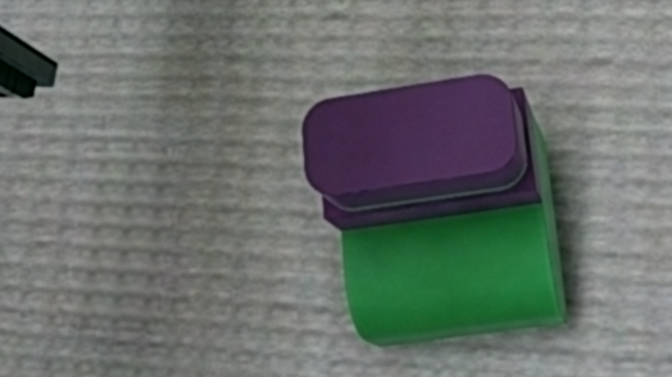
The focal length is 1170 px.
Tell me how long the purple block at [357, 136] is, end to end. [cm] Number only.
6.6
